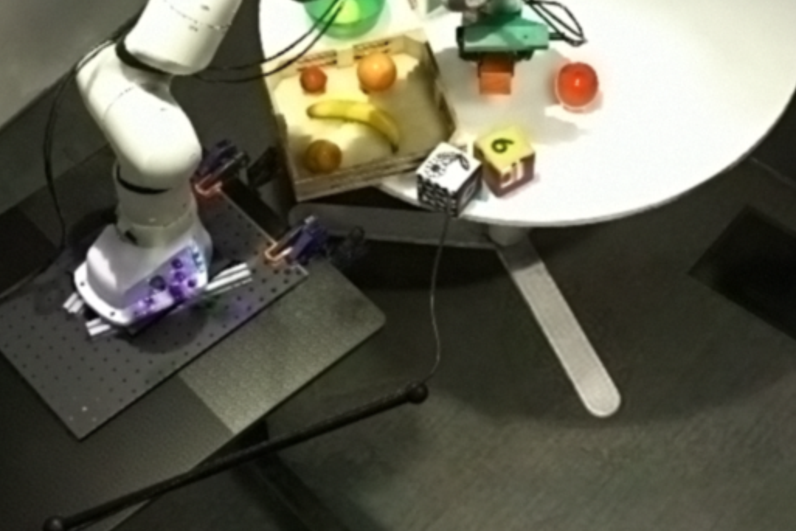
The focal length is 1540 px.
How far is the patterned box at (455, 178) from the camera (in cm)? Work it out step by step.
Real size ≈ 10.7 cm
Endpoints: (438, 211), (468, 154)
Size in pixels = sqrt((468 - 438)^2 + (211 - 154)^2) = 64 px
Distance from the camera = focal length * real size / size in pixels = 1540 * 10.7 / 64 = 257.5 cm
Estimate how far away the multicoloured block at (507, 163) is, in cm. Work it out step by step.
Real size ≈ 10.4 cm
Endpoints: (492, 132), (519, 186)
Size in pixels = sqrt((519 - 492)^2 + (186 - 132)^2) = 60 px
Distance from the camera = focal length * real size / size in pixels = 1540 * 10.4 / 60 = 266.9 cm
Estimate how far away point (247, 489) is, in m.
3.163
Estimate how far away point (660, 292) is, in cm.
336.6
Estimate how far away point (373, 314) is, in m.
2.434
